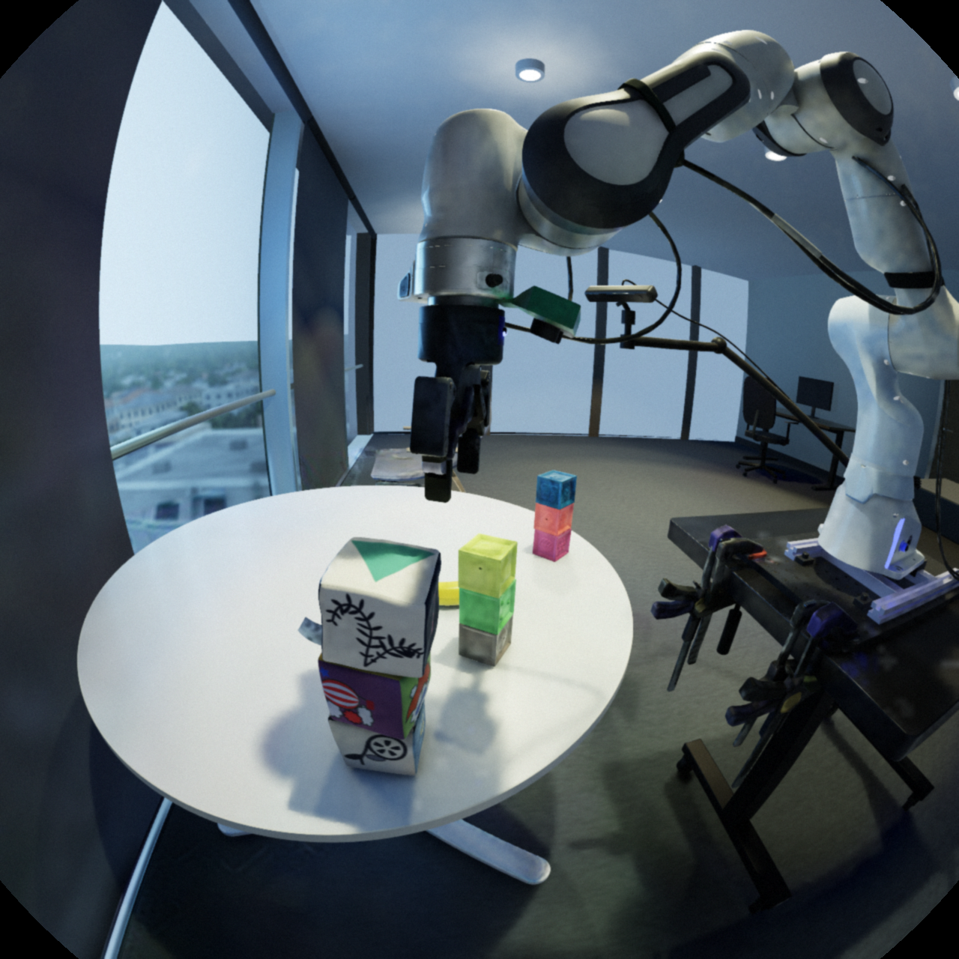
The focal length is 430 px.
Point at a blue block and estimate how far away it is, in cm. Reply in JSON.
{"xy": [559, 497], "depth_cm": 76.9}
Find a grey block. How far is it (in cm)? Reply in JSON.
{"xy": [491, 651], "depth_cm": 52.0}
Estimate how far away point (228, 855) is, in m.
0.658
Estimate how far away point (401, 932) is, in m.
0.559
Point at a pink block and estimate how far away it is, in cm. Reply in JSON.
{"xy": [554, 552], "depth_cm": 80.4}
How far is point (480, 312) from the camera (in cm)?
32.4
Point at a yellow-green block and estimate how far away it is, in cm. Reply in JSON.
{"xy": [482, 570], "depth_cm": 49.3}
